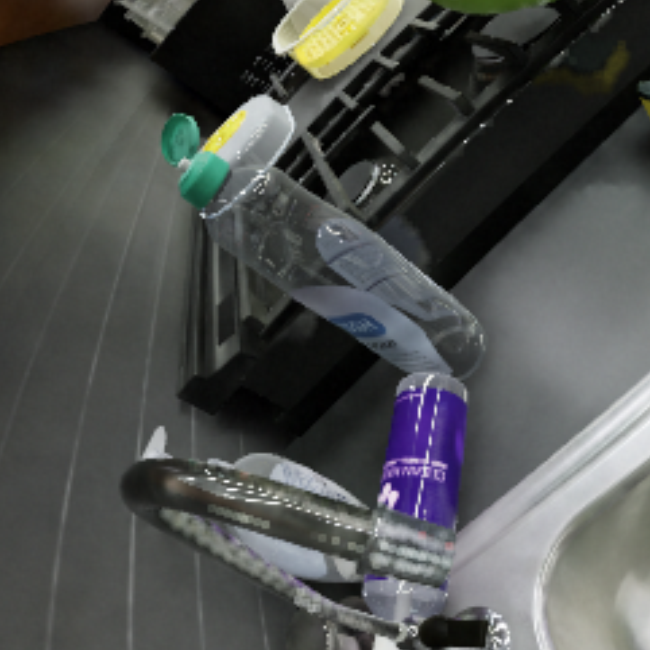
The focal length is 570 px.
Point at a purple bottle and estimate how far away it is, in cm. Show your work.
Position in the image: (414, 473)
Endpoints: (388, 442), (463, 454)
Span in the image = sqrt((463 - 388)^2 + (454 - 442)^2) = 76 px
Physical span ≈ 4.5 cm
Depth = focal length * physical span / span in the image = 570 * 4.5 / 76 = 33.8 cm
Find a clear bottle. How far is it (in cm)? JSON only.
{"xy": [405, 325], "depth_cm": 34.4}
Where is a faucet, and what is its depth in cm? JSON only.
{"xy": [230, 500], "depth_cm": 7.7}
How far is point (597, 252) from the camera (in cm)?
35.2
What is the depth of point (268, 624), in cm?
36.1
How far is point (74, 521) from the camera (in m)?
0.30
